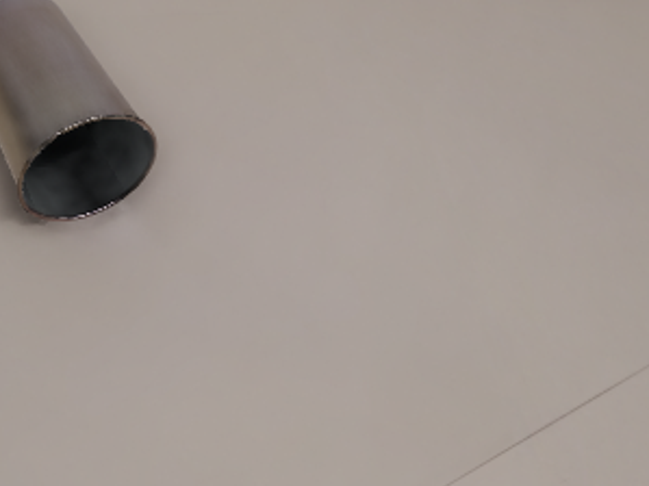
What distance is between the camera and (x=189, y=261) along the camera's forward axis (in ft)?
2.120

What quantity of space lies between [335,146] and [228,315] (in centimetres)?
11.5

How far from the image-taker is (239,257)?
0.655m

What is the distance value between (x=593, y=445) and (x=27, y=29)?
0.296 meters

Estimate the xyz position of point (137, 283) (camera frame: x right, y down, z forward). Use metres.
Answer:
(-0.078, 0.017, 0.632)

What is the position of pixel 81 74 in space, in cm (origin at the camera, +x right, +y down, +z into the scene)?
(-9.8, -6.7, 61.7)

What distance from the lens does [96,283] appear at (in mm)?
626

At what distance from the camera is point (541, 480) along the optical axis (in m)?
0.631

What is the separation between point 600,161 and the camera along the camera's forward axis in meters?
0.755

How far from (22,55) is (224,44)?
0.131 m

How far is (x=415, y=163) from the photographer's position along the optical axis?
2.355ft

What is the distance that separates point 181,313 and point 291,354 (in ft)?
0.161

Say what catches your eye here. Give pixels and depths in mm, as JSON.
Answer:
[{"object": "silver metal cup", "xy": [85, 142], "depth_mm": 659}]

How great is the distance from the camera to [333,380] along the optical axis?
631mm

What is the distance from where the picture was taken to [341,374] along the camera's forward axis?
0.634m
